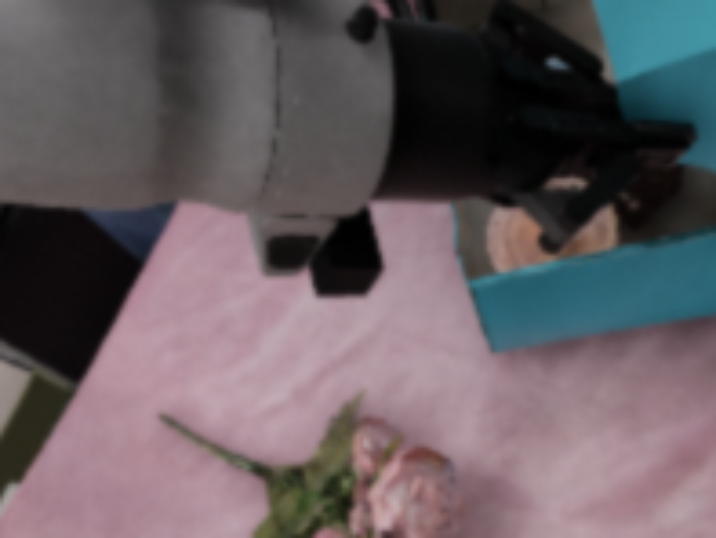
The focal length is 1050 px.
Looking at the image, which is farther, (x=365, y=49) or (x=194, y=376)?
(x=194, y=376)

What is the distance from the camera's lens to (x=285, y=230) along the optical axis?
17.57 inches

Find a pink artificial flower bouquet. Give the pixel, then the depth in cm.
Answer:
(412, 503), 63.0 cm

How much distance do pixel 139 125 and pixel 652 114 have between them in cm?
24.7

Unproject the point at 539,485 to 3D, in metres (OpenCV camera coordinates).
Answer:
(0.125, 0.149, 0.702)

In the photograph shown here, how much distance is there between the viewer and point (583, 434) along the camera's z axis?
27.85 inches

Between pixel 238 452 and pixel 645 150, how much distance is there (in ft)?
1.350

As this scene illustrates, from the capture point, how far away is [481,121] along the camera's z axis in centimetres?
42.5

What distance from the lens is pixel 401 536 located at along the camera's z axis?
631mm

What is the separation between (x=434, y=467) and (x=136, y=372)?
0.281 m

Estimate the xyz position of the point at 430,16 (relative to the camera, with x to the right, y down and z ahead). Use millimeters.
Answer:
(53, -178, 762)

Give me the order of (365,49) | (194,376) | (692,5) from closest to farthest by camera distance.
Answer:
1. (365,49)
2. (692,5)
3. (194,376)

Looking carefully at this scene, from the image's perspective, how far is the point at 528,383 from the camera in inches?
28.88

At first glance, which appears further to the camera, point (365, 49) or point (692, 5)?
point (692, 5)

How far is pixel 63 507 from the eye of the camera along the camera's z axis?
0.800 m

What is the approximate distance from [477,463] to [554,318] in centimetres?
11.6

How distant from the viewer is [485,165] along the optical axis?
0.435m

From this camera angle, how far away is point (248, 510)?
2.477ft
